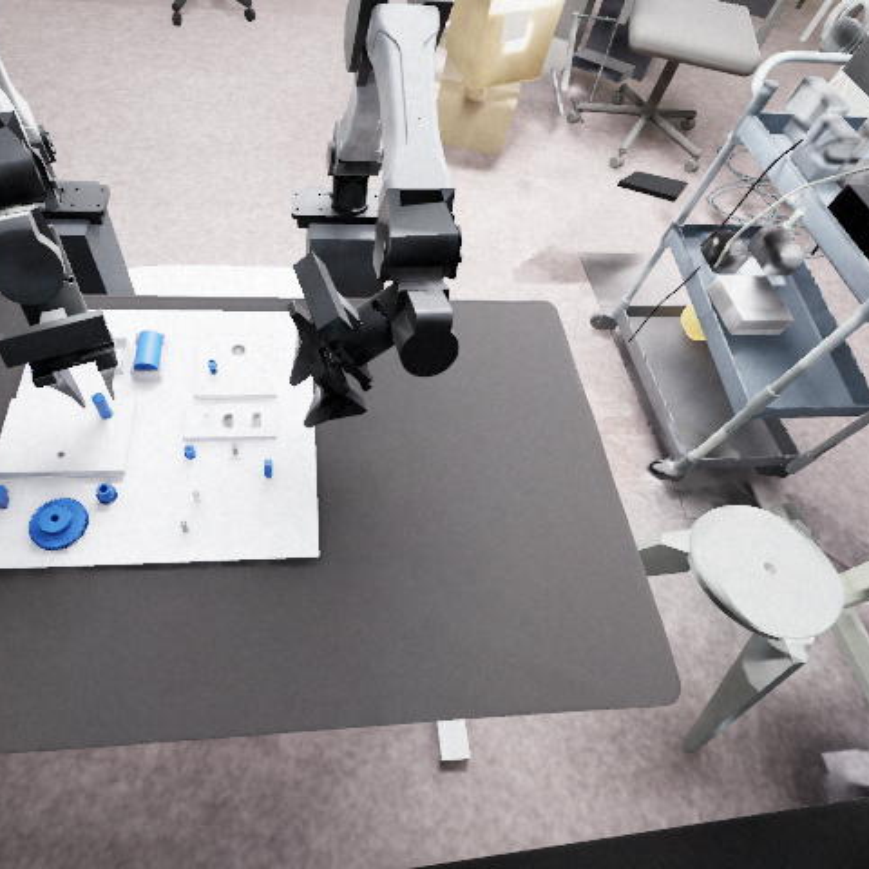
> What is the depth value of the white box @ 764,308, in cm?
144
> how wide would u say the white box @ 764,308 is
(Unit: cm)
16
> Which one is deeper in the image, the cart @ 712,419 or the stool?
cart
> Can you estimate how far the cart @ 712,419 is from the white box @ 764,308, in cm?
39
